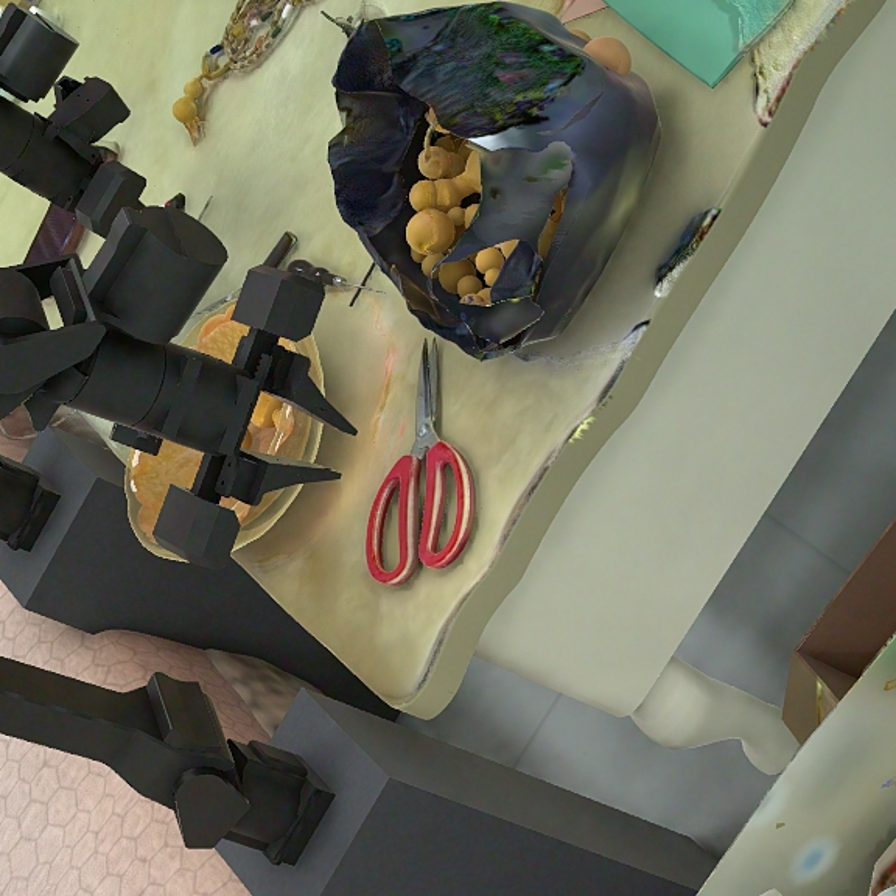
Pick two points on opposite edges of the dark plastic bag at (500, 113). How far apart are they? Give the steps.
True span: about 23.0 cm
Opposite edges: (395, 286), (559, 18)
Span in the image = sqrt((559 - 395)^2 + (286 - 18)^2) = 314 px
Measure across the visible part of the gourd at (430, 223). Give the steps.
True span: about 5.6 cm
Opposite edges: (430, 180), (430, 254)
Span in the image = 254 - 180 = 74 px
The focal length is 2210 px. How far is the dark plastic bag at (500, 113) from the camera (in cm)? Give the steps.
Distance from the camera = focal length * true span / span in the image = 2210 * 23.0 / 314 = 161.9 cm
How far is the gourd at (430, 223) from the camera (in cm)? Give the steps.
Distance from the camera = focal length * true span / span in the image = 2210 * 5.6 / 74 = 167.2 cm
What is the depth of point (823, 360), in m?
1.672
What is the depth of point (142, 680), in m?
1.997
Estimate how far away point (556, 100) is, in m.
1.506
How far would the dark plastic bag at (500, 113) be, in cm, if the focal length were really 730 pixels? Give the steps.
Distance from the camera = focal length * true span / span in the image = 730 * 23.0 / 314 = 53.5 cm
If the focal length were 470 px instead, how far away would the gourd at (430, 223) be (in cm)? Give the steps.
Distance from the camera = focal length * true span / span in the image = 470 * 5.6 / 74 = 35.6 cm
